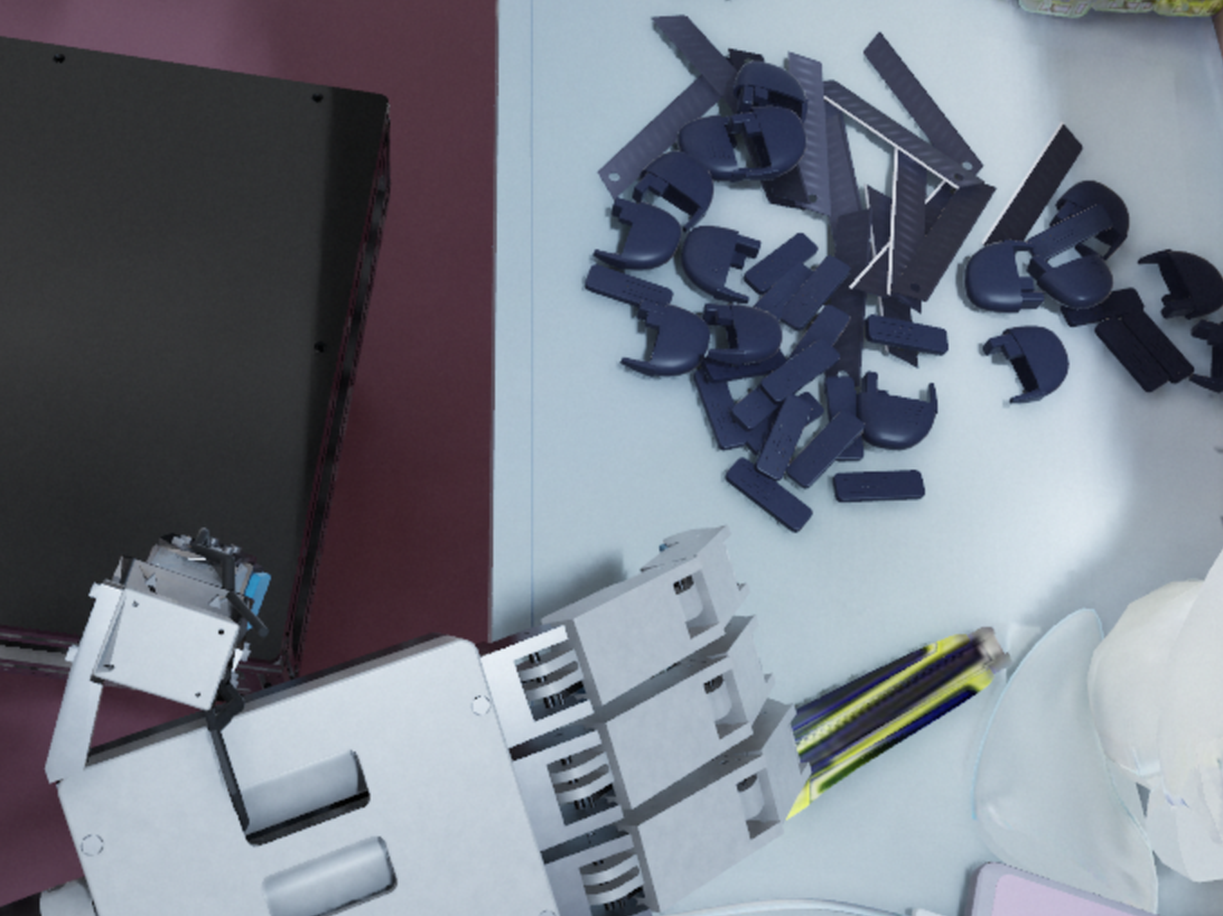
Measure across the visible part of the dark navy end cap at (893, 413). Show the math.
Real span ≈ 3.6 cm
Endpoints: (856, 406), (933, 421)
Apparent span = √((933 − 856)² + (421 − 406)²) = 78 px
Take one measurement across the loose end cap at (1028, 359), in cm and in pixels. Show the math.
Real span ≈ 3.8 cm
Endpoints: (1012, 327), (1047, 395)
Apparent span = √((1047 − 1012)² + (395 − 327)²) = 76 px
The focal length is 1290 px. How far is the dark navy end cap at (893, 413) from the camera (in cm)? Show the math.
Depth = focal length × real span ÷ apparent span = 1290 × 3.6 ÷ 78 = 59.5 cm
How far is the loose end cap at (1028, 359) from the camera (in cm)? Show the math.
Depth = focal length × real span ÷ apparent span = 1290 × 3.8 ÷ 76 = 64.5 cm
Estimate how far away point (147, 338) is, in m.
1.007
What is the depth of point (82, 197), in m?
1.052
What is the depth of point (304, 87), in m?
1.116
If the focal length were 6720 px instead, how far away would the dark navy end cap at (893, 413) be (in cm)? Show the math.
Depth = focal length × real span ÷ apparent span = 6720 × 3.6 ÷ 78 = 310.2 cm
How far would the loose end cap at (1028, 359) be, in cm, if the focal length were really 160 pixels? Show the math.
Depth = focal length × real span ÷ apparent span = 160 × 3.8 ÷ 76 = 8.0 cm
